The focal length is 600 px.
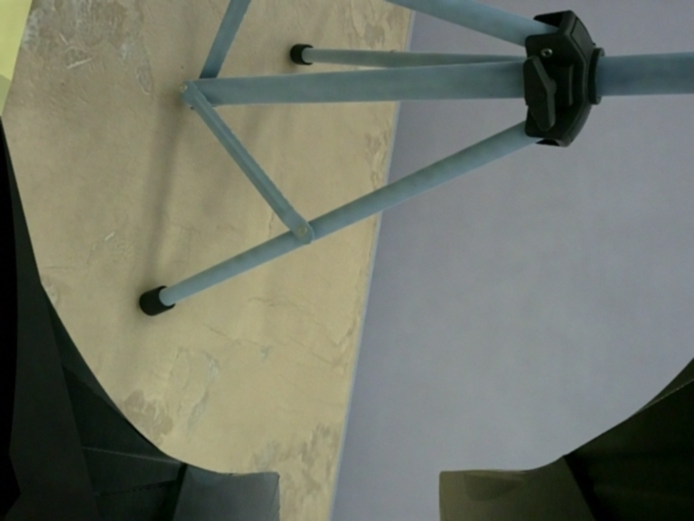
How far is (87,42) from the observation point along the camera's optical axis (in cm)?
38.3

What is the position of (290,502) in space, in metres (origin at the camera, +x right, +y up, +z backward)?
(-0.061, -0.262, -0.647)

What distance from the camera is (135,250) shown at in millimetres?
434

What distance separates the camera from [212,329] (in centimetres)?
51.3

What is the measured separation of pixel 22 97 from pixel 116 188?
3.29 inches

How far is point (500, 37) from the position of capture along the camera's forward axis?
288 millimetres

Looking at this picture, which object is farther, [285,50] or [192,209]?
[285,50]

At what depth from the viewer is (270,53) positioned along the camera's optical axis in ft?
1.755

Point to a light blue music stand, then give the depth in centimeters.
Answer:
[547, 69], 28.4 centimeters

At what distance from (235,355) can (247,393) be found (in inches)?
1.76

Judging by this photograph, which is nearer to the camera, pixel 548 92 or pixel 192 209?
pixel 548 92

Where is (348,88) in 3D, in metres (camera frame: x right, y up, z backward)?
(0.001, 0.103, -0.356)

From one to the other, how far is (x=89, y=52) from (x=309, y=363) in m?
0.380

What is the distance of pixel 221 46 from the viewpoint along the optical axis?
1.299ft

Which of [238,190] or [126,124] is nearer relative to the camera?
[126,124]

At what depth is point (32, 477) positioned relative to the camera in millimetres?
16

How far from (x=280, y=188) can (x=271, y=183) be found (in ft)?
0.634

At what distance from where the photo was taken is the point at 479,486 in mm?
91
